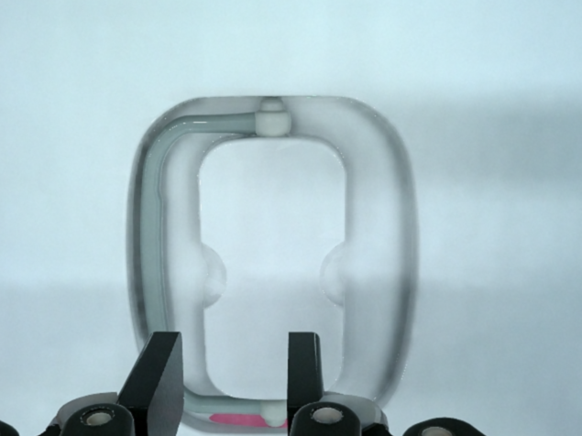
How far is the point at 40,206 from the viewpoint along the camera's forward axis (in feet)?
0.736

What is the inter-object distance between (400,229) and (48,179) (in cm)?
12.2

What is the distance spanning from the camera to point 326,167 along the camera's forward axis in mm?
223

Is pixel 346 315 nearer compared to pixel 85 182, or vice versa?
pixel 85 182

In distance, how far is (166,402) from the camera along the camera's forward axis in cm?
14.3

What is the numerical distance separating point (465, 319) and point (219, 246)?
0.091 m

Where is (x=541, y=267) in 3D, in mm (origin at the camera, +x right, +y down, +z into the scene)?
(87, 17, 233)

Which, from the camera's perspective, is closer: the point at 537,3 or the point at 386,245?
the point at 537,3

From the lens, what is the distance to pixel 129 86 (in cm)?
21.4

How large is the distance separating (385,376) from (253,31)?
13.5cm

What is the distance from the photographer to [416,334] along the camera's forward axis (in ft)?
0.783

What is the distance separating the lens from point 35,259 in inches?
9.03

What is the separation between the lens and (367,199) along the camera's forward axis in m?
0.234

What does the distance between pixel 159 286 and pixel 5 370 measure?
0.065 m

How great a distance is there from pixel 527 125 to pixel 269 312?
108 mm

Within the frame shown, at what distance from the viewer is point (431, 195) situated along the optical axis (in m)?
0.225

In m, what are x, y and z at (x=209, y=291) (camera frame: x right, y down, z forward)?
(-0.029, 0.027, 0.239)

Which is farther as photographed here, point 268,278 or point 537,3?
point 268,278

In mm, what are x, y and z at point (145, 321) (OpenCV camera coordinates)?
(-54, 38, 245)

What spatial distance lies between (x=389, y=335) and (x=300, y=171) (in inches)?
2.86

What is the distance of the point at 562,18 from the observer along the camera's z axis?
0.687 feet
